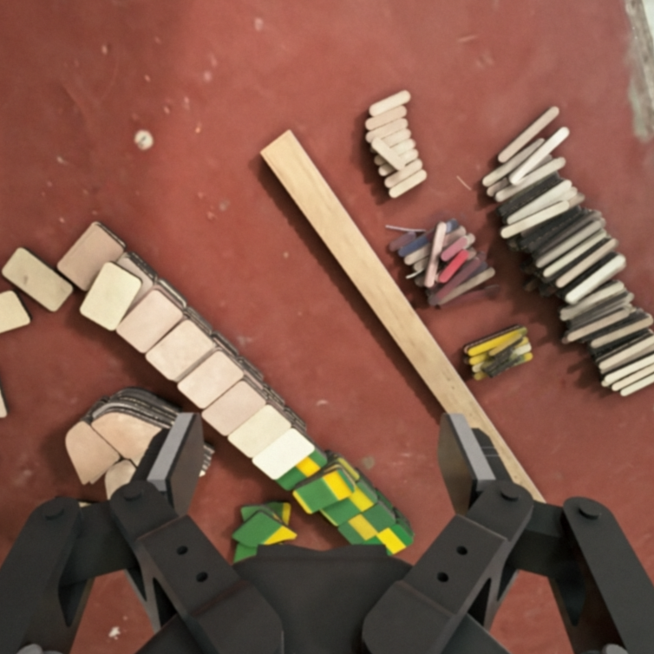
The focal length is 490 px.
the spot at pixel (424,507) distance from lens: 18.5 inches.
true distance the beige wedge @ (123,429) to the spot at pixel (564,474): 15.2 inches.
the light wooden strip @ (457,397) z-depth: 16.2 inches.
camera range to the spot at pixel (564,474): 18.0 inches.
measured depth of the spot at pixel (83,320): 15.4 inches.
sensor-to-beige wedge @ (123,429) distance: 14.9 inches.
distance from the spot at pixel (424,507) to the light wooden strip @ (457,397): 5.0 inches.
